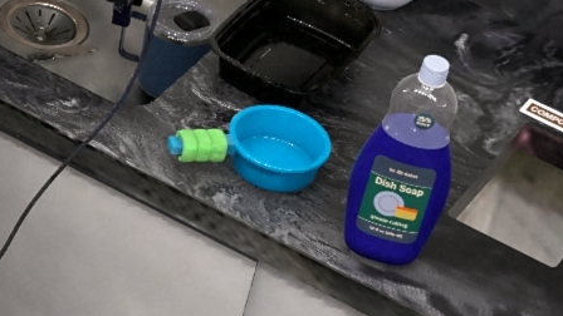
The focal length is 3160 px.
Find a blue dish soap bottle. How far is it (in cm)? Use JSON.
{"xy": [395, 166], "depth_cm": 347.1}
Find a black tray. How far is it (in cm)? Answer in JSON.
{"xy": [319, 24], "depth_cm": 388.3}
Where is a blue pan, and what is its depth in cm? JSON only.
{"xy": [278, 151], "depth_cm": 366.6}
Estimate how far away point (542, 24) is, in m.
3.995
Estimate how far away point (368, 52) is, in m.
3.879
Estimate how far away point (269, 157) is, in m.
3.652
